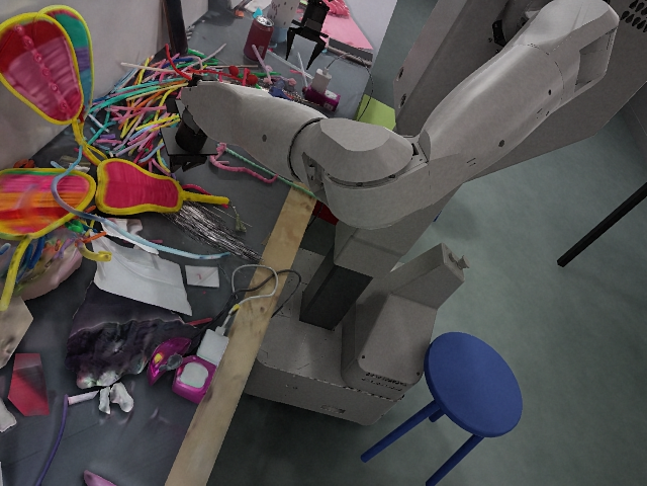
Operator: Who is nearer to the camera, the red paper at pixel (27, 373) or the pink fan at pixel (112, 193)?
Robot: the red paper
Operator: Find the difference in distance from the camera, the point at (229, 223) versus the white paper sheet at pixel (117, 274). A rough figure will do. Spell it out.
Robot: twenty-eight centimetres
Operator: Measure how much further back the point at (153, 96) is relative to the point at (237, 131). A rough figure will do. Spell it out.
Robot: forty-two centimetres
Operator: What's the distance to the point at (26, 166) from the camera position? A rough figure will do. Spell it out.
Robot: ninety-one centimetres
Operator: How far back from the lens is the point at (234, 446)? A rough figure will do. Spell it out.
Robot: one hundred fifty centimetres
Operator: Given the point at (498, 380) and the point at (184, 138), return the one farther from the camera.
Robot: the point at (498, 380)
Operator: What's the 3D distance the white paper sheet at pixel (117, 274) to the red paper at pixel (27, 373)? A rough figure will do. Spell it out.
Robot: eighteen centimetres
